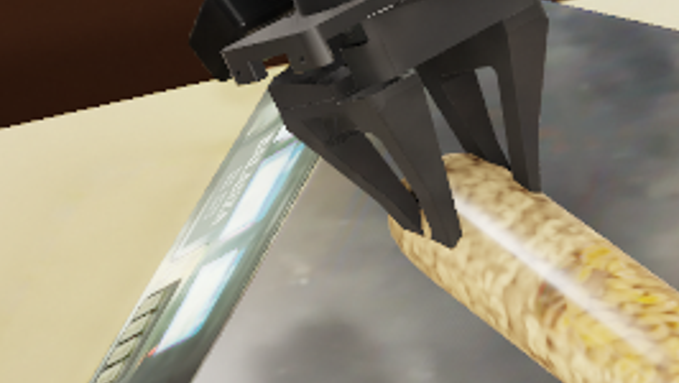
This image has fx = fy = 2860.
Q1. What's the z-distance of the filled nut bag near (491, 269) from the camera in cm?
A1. 96.8 cm

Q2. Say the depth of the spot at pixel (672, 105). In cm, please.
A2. 117.8 cm

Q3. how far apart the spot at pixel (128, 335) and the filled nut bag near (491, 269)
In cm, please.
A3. 26.1 cm

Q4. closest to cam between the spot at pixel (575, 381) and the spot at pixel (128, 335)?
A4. the spot at pixel (575, 381)

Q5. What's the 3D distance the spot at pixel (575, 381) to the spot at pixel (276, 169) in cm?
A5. 29.7 cm

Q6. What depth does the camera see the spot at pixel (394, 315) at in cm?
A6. 108.8 cm

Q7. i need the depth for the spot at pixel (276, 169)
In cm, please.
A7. 121.5 cm

